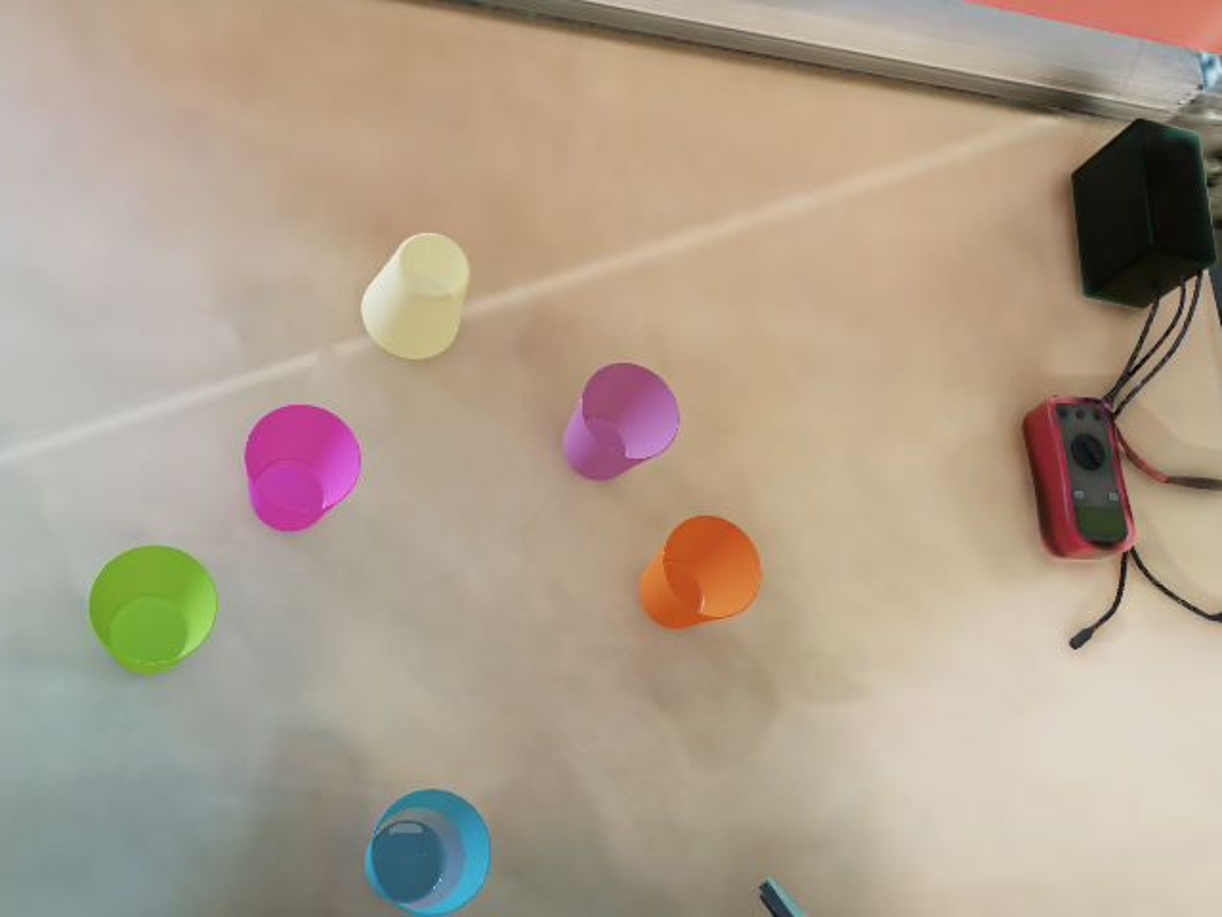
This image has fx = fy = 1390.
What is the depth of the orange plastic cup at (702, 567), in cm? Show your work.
Actual size: about 9.3 cm
Edge pixels: (639, 583), (757, 555)
Size in the image = sqrt((757 - 639)^2 + (583 - 555)^2) = 121 px
Distance from the camera = focal length * actual size / size in the image = 1390 * 9.3 / 121 = 106.8 cm
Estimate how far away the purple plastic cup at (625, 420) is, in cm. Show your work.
Actual size: about 9.9 cm
Edge pixels: (600, 481), (648, 368)
Size in the image = sqrt((648 - 600)^2 + (481 - 368)^2) = 123 px
Distance from the camera = focal length * actual size / size in the image = 1390 * 9.9 / 123 = 111.9 cm
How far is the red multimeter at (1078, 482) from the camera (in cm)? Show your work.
Actual size: about 14.6 cm
Edge pixels: (1064, 395), (1092, 561)
Size in the image = sqrt((1092 - 1064)^2 + (561 - 395)^2) = 168 px
Distance from the camera = focal length * actual size / size in the image = 1390 * 14.6 / 168 = 120.8 cm
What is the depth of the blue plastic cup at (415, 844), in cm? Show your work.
Actual size: about 8.3 cm
Edge pixels: (376, 825), (484, 879)
Size in the image = sqrt((484 - 376)^2 + (879 - 825)^2) = 121 px
Distance from the camera = focal length * actual size / size in the image = 1390 * 8.3 / 121 = 95.3 cm
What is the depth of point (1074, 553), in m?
1.190
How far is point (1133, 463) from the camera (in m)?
1.273
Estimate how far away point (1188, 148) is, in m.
1.301
